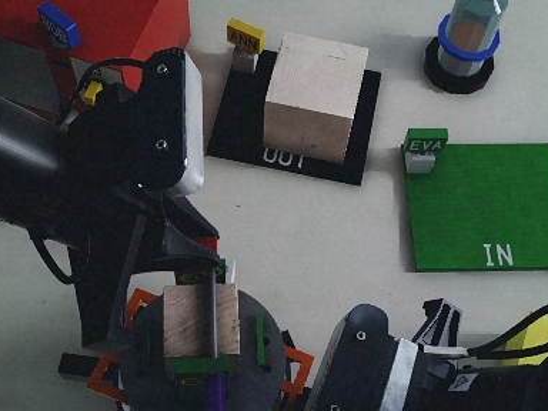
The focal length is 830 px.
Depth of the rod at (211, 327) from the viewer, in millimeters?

530 mm.

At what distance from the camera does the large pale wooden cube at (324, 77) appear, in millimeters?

735 mm.

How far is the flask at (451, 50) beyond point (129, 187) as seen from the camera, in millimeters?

356 mm.

